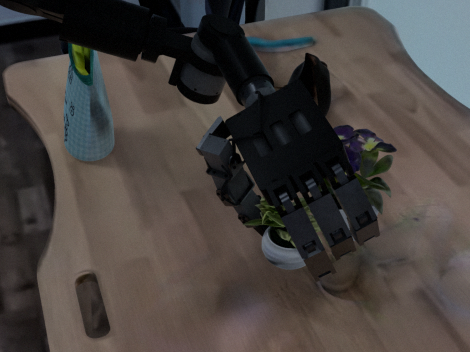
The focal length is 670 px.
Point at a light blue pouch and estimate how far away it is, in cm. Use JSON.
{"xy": [79, 109], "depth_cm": 101.7}
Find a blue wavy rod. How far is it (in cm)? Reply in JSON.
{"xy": [255, 44], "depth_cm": 134.7}
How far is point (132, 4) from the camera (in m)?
0.883
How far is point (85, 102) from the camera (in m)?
0.993
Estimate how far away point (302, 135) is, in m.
0.741
